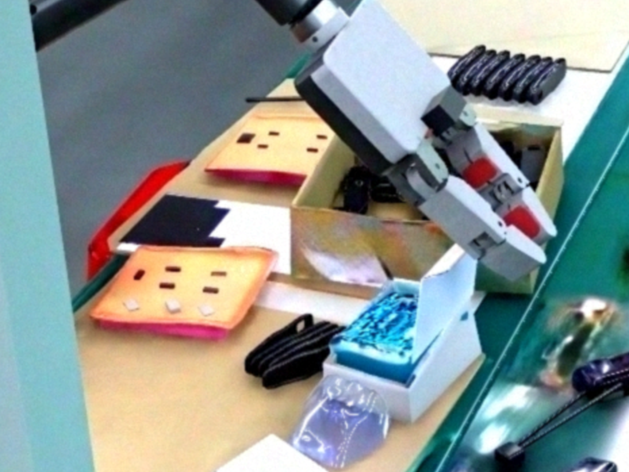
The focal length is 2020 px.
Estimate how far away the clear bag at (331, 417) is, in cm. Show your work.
True size ~ 7.9 cm
Edges: (304, 404), (381, 442)
Size in the image = sqrt((381 - 304)**2 + (442 - 404)**2) = 86 px
Distance from the camera = focal length * true size / size in the image = 2020 * 7.9 / 86 = 185.6 cm
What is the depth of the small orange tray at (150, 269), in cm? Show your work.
True size ~ 15.5 cm
Edges: (105, 291), (258, 293)
Size in the image = sqrt((258 - 105)**2 + (293 - 291)**2) = 153 px
Distance from the camera = focal length * true size / size in the image = 2020 * 15.5 / 153 = 204.6 cm
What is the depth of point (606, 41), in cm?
257.9
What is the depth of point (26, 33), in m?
1.03
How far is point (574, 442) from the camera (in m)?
1.82
